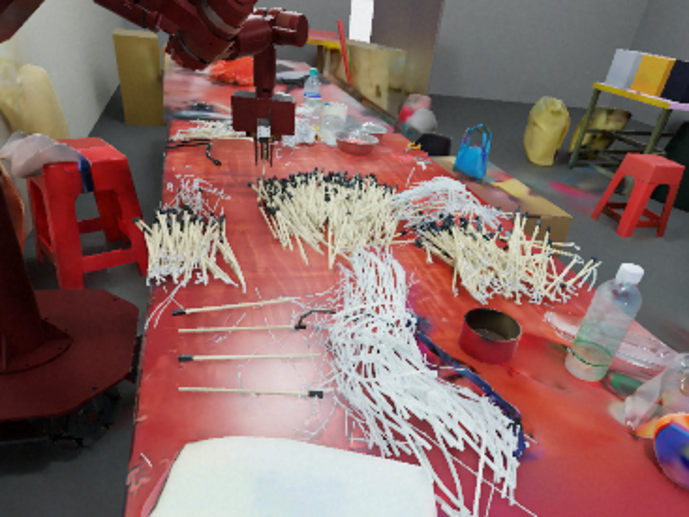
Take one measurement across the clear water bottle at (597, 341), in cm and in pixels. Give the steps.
True size ≈ 17.1 cm
Endpoints: (579, 377), (627, 282)
Size in the image = √((627 - 579)² + (377 - 282)²) = 106 px
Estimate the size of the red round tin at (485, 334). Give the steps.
True size ≈ 9.7 cm
Endpoints: (462, 327), (518, 345)
Size in the image = √((518 - 462)² + (345 - 327)²) = 59 px
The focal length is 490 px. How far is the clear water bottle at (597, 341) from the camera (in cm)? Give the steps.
Depth = focal length · true size / size in the image = 490 · 17.1 / 106 = 79.0 cm
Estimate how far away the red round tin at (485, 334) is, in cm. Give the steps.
Depth = focal length · true size / size in the image = 490 · 9.7 / 59 = 80.6 cm
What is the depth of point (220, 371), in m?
0.712
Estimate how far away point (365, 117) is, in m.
2.234
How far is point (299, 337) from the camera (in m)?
0.804
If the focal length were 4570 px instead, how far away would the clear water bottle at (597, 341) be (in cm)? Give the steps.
Depth = focal length · true size / size in the image = 4570 · 17.1 / 106 = 737.2 cm
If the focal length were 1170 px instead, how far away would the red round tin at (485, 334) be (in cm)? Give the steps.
Depth = focal length · true size / size in the image = 1170 · 9.7 / 59 = 192.4 cm
